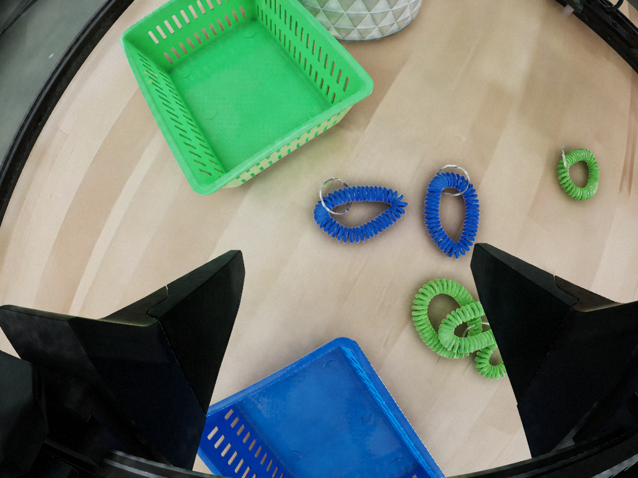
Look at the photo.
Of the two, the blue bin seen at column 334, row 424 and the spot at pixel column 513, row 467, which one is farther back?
I think the blue bin seen at column 334, row 424.
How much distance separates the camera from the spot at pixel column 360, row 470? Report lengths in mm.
199 mm from the camera.
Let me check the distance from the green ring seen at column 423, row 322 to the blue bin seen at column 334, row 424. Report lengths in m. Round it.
Close to 0.10 m.
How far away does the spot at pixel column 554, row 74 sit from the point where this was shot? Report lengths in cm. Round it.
It's roughly 22 cm from the lens.
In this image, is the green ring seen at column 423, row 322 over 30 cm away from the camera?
Nope.
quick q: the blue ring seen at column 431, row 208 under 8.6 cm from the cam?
Nope.
